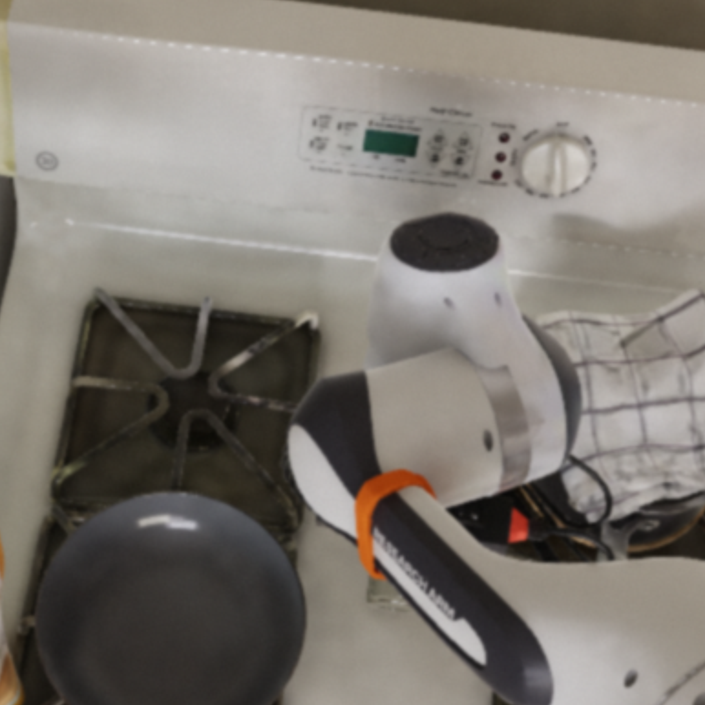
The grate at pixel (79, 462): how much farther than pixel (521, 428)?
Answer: 317 mm.
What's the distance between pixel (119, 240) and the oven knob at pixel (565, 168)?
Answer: 430 mm.
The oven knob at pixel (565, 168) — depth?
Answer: 1112 mm.
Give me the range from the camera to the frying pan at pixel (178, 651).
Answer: 1050 mm.
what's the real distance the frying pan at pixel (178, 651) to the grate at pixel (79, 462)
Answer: 185 mm.
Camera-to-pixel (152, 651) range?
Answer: 1047 mm.
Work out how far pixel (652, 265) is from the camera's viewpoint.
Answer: 1285 mm.
